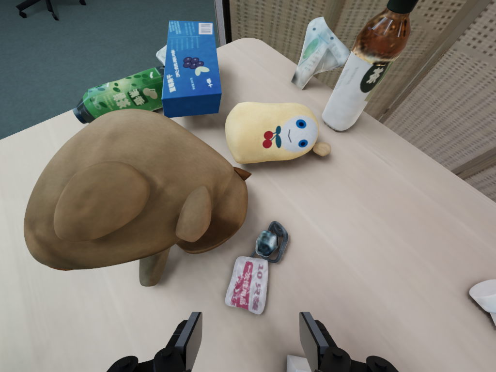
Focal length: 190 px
Q: What side-to-side motion aligns the claw with the dark gadget at (265, 246)? I need it in mm. Don't use digits.
A: Twenty-two millimetres right
Q: Which side of the fingers is the yellow plush toy at (275, 128) on, and how far over? I need it in mm. Don't use digits.
A: Forty millimetres right
Q: Which is in closer range of the fingertips, the tea bottle at (386, 40) or the spot at (416, 368)?
A: The spot at (416, 368)
Q: What is the Euclidean distance from the gripper fingertips to the blue box at (190, 95)? I need it in mm. Don't use digits.
A: Three hundred five millimetres
Q: What movement along the gripper's own three axes takes its tips to the spot at (304, 178)? I need it in mm. Don't use digits.
A: Ninety-seven millimetres right, one hundred thirty millimetres up, one hundred eighty-six millimetres forward
Q: sideways offset the spot at (347, 319) vs gripper
I need it in mm. Don't use digits.
A: One hundred twenty-five millimetres right
